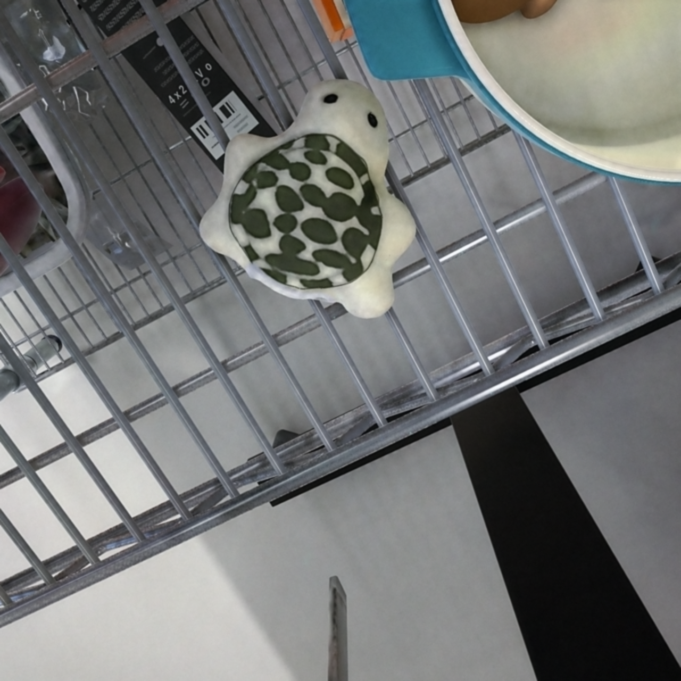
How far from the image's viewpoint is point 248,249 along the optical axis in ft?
0.706

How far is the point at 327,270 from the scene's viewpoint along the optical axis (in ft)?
0.695

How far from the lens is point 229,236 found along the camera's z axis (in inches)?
8.53

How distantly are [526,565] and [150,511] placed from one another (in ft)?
1.175

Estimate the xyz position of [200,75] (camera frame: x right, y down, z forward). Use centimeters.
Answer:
(-12.5, -23.6, 66.3)

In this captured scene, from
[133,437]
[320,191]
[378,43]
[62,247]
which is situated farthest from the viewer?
[62,247]

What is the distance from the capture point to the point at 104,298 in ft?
0.794

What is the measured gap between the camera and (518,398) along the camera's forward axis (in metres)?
0.796

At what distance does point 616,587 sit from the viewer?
49.7 cm

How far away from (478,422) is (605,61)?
608 millimetres

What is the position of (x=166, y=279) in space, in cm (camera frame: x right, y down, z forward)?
(-5.7, -2.0, 24.1)

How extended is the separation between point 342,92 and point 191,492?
16.2 centimetres

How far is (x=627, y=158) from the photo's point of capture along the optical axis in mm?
186

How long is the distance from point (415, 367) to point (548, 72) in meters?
0.100

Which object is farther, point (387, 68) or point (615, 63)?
point (615, 63)

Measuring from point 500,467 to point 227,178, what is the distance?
0.540 metres

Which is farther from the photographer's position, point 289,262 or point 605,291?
point 605,291

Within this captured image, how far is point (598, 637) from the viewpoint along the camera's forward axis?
469 mm

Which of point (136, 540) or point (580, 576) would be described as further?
point (580, 576)

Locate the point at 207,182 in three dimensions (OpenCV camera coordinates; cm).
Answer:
(-14.5, -17.2, 81.0)

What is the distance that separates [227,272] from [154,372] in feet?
0.143

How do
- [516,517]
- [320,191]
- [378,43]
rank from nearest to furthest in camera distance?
[378,43]
[320,191]
[516,517]

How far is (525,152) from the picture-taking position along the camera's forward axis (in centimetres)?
22.6
